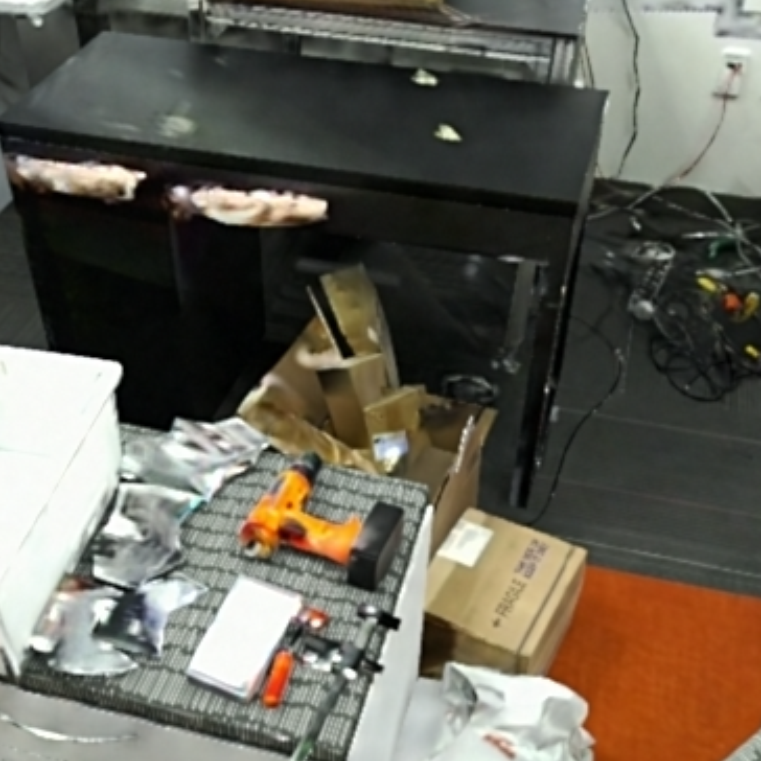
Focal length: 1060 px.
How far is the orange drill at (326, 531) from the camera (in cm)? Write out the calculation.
Actual size ≈ 19.8 cm
Edge pixels: (267, 493), (388, 571)
Apparent size = √((388 - 267)² + (571 - 493)²) = 144 px
Depth = focal length × actual size / apparent size = 1060 × 19.8 / 144 = 145.8 cm
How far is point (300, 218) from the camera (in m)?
1.964
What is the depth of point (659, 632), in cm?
209.5
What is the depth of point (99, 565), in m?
1.401
